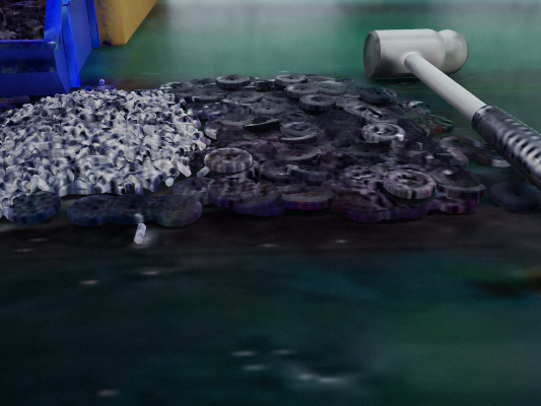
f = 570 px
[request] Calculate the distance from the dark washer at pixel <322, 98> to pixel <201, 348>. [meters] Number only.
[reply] 0.189
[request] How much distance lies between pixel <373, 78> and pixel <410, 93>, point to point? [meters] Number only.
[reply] 0.031
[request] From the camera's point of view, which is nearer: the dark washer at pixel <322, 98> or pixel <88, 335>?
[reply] pixel <88, 335>
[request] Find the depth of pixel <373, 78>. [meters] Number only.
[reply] 0.367
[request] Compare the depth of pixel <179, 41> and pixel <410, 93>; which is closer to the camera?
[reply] pixel <410, 93>
